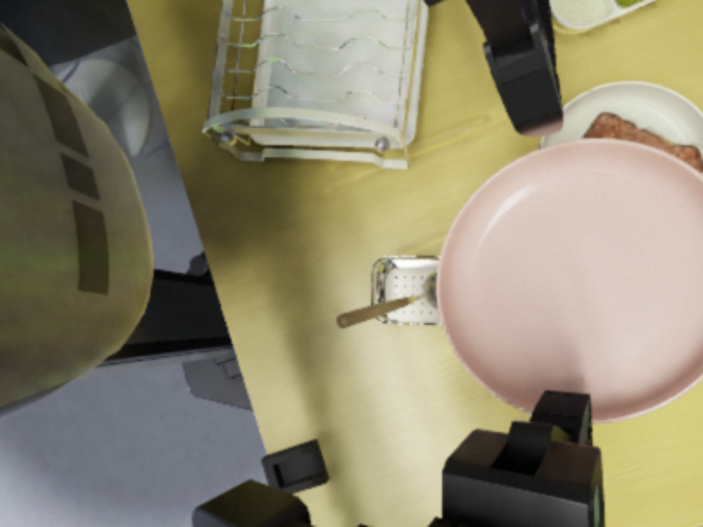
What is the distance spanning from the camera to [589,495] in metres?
0.13

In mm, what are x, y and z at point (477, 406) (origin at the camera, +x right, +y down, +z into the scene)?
(165, 188, 516)

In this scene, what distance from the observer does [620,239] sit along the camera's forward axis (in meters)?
0.30

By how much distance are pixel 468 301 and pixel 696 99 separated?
0.43m

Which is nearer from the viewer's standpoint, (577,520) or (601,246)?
(577,520)

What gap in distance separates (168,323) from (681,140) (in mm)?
764

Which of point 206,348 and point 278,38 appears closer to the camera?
point 278,38

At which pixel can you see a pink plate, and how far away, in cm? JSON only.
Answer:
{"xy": [634, 225], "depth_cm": 29.7}

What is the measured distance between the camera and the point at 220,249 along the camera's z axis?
0.63m

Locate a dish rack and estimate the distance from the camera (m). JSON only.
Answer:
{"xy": [249, 114], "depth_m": 0.495}

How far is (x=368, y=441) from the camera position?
1.781ft

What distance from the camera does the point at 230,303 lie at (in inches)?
24.22

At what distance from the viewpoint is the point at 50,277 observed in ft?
0.75

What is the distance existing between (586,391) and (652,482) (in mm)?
302

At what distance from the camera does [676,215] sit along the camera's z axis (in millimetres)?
281

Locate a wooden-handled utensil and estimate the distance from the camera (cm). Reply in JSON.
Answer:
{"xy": [427, 289], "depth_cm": 52.2}

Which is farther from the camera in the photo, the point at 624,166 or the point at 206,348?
the point at 206,348

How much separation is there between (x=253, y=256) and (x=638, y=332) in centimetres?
48.5

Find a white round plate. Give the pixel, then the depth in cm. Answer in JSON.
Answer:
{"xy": [636, 99], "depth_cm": 51.1}

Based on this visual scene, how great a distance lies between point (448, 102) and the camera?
1.903 ft

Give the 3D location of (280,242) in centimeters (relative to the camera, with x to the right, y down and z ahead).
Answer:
(-9.8, -2.6, 61.0)
